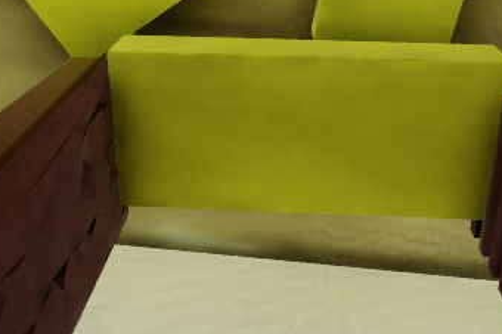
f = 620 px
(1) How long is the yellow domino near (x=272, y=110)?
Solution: 4.4 centimetres
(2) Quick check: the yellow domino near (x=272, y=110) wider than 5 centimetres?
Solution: no
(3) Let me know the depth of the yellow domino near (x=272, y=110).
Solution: 7.2 centimetres
